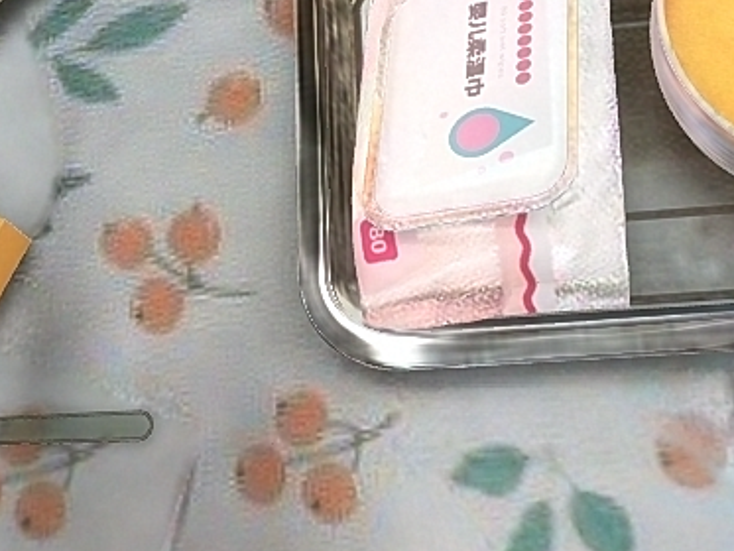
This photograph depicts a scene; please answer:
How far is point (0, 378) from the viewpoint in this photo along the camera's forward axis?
31.7cm

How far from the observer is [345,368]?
30.7cm

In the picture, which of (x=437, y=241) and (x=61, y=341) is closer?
(x=437, y=241)

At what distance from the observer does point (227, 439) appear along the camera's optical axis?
0.992 ft

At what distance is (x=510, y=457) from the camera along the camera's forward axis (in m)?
0.29

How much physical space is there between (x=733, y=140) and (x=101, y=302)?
0.723 ft

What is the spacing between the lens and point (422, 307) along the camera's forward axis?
0.978 ft

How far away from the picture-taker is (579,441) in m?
0.29

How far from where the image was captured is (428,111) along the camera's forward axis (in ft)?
0.94

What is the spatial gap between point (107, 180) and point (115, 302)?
5.1 centimetres

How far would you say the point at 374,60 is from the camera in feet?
1.02

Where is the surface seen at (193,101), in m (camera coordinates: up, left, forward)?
(0.070, 0.070, 0.348)

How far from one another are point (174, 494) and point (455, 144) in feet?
0.49

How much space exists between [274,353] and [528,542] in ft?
0.34

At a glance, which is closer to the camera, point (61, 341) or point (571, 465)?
point (571, 465)

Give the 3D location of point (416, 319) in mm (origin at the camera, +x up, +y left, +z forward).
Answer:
(-15, -16, 296)

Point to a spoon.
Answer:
(60, 424)
